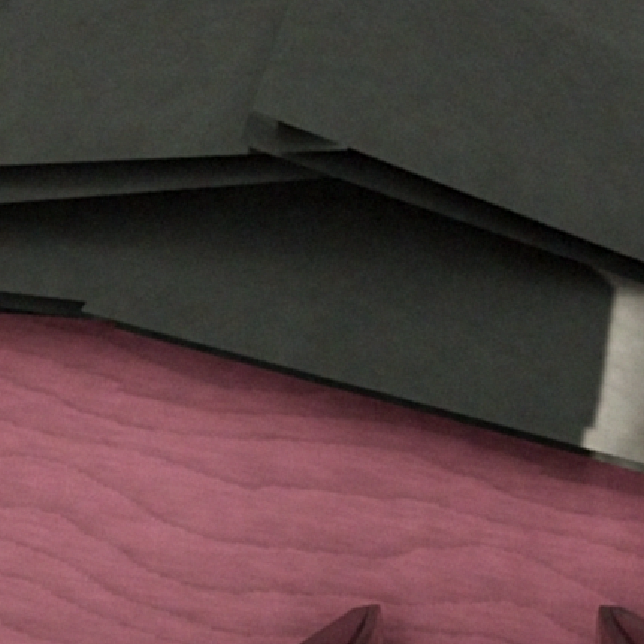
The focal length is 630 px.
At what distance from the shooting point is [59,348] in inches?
4.29

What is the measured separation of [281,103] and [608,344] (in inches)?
2.04

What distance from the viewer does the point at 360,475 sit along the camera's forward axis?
91 millimetres

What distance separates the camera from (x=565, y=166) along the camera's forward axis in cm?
8.1

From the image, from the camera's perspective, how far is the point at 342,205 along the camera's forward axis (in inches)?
3.76

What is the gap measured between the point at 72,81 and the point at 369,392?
0.055 m

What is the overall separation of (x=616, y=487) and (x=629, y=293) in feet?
0.094

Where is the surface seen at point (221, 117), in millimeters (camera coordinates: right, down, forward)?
(-10, -24, 80)

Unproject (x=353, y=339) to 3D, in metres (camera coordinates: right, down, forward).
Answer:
(0.005, 0.003, 0.084)

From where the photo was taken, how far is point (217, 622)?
0.083 meters

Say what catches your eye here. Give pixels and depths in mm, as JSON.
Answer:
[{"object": "folded dark garment", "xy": [342, 97], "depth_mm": 75}]

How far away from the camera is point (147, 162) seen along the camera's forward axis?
8.6 cm

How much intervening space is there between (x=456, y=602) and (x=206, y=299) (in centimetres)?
5.2

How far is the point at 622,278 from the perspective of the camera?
3.38 inches

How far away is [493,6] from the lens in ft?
0.322
